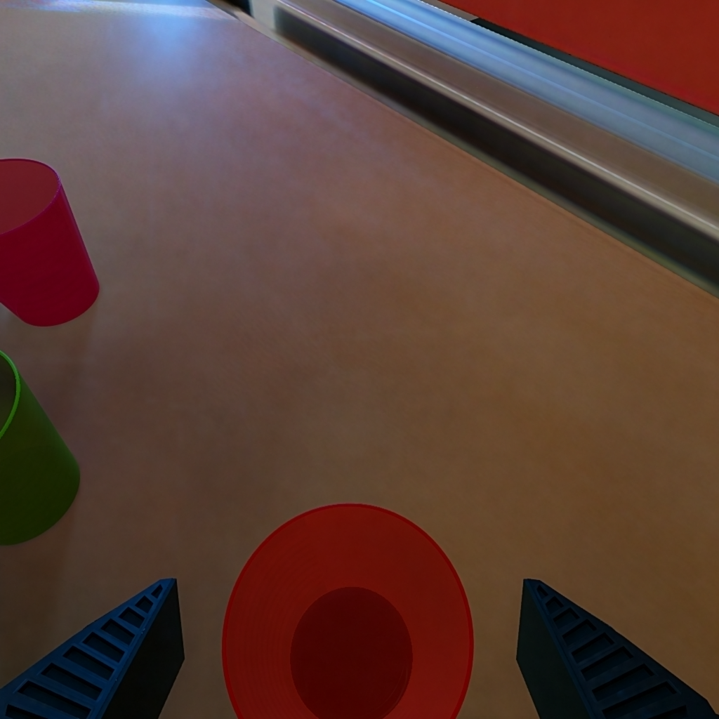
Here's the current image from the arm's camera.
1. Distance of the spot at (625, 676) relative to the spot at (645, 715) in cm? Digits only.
1.0
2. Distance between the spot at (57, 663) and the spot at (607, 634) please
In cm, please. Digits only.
12.7
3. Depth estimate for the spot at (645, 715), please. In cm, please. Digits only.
9.8
